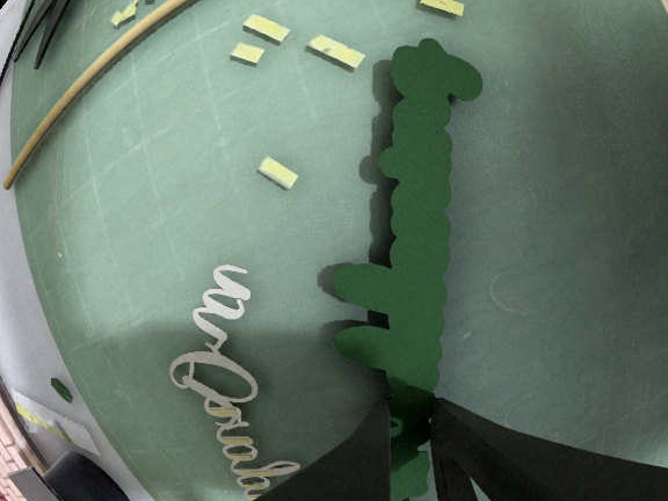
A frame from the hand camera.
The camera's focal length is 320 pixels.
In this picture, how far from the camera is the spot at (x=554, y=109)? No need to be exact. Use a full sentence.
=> Judging by eye, the spot at (x=554, y=109) is 7 cm from the camera.
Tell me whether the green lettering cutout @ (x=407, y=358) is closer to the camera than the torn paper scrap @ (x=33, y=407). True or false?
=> True.
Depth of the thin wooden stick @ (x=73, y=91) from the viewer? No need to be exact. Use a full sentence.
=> The estimated depth of the thin wooden stick @ (x=73, y=91) from the camera is 8 cm.
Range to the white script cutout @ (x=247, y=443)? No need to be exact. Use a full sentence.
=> The camera is separated from the white script cutout @ (x=247, y=443) by 9 cm.
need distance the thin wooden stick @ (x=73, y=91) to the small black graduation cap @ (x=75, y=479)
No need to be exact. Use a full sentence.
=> In the real scene, the thin wooden stick @ (x=73, y=91) and the small black graduation cap @ (x=75, y=479) are separated by 17 cm, point to point.
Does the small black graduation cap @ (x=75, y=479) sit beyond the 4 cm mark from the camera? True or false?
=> True.
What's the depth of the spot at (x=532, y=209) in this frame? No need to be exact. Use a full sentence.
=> The spot at (x=532, y=209) sits 8 cm from the camera.
